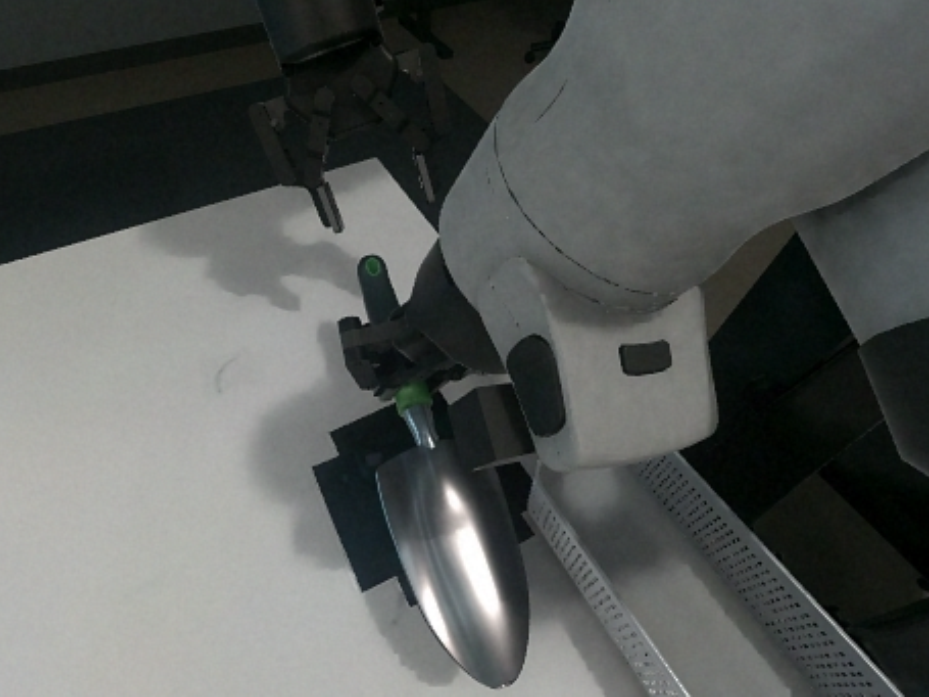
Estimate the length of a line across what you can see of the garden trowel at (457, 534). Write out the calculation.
True size ~ 7.2 cm
Endpoints: (398, 554), (511, 517)
Size in the image = sqrt((511 - 398)**2 + (554 - 517)**2) = 119 px
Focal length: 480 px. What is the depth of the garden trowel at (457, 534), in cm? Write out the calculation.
Distance = focal length * true size / size in the image = 480 * 7.2 / 119 = 29.0 cm
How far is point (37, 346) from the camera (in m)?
0.476
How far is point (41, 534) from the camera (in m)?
0.363
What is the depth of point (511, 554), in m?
0.280
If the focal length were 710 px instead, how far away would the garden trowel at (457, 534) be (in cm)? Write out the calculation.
Distance = focal length * true size / size in the image = 710 * 7.2 / 119 = 43.0 cm
